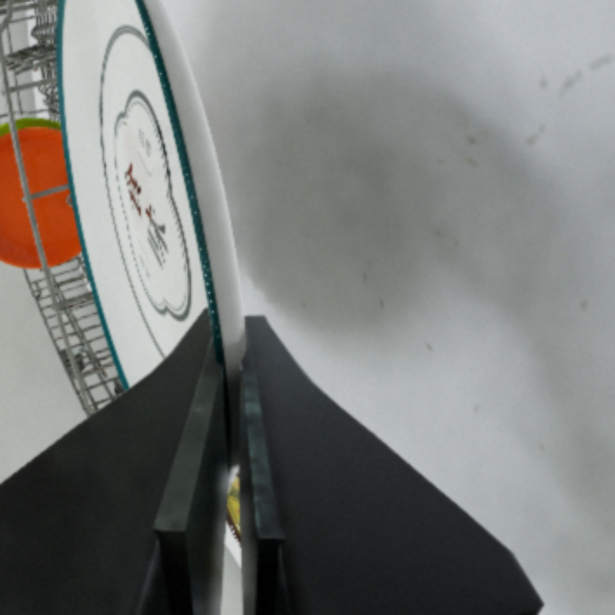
> The surface at (523,428) further away than the surface at (275,261)? (Y/N)
N.
> Let me know the depth of the white plate near (132,249). I need it in mm. Reply in plain English.
Somewhere near 177 mm.
> Distance of the surface at (544,26) from the lens, in mm? Reply in plain English.
Estimated at 92 mm.
> Is the surface at (403,421) located more distant from the camera compared to the surface at (612,103)? (Y/N)
Y.
> How far away from the viewer does the surface at (92,185) sit, in mm? Reply in plain English.
200 mm from the camera.
> Work out how far the surface at (26,155) is from the white plate near (132,249). I need it in mm. Reply in plain English.
I'd say 329 mm.
> please estimate depth for the surface at (26,155)
I need it in mm. Reply in plain English.
The depth is 402 mm.
